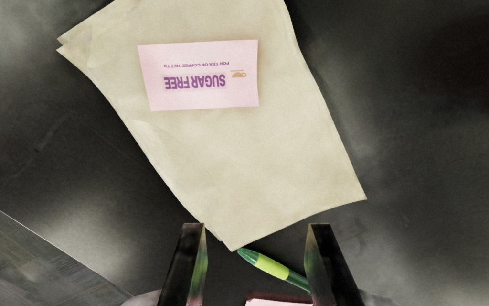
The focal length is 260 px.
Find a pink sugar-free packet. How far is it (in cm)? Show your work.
Position in the image: (228, 69)
Edges: (143, 78), (256, 72)
Apparent size = sqrt((256 - 143)**2 + (78 - 72)**2) = 113 px
Real size ~ 6.1 cm
Depth = focal length * real size / apparent size = 260 * 6.1 / 113 = 14.0 cm
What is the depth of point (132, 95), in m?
0.14
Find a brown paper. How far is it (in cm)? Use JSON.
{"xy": [292, 137], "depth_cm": 15.7}
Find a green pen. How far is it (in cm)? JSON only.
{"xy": [301, 280], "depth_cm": 21.3}
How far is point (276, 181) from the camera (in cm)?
17.1
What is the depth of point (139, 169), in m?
0.17
